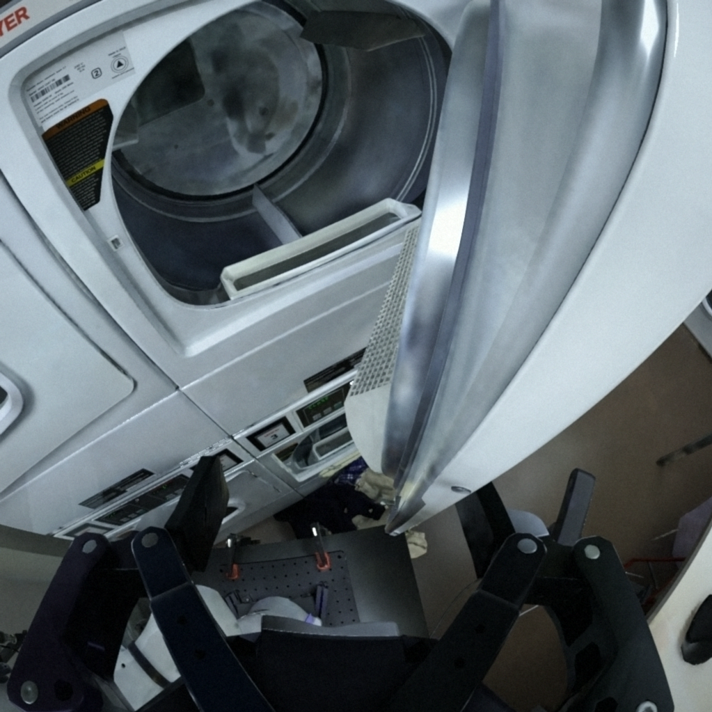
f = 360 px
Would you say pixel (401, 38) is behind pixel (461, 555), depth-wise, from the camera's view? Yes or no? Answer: no
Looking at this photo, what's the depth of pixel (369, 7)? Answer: 43.7 centimeters
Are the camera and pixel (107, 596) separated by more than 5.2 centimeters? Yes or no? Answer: yes
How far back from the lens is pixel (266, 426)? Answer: 87.1 centimeters
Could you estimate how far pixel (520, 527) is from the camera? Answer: 8.8 centimeters
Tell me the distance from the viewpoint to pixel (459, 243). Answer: 11.7 centimeters
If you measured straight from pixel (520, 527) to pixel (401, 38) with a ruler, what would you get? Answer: 66.8 centimeters
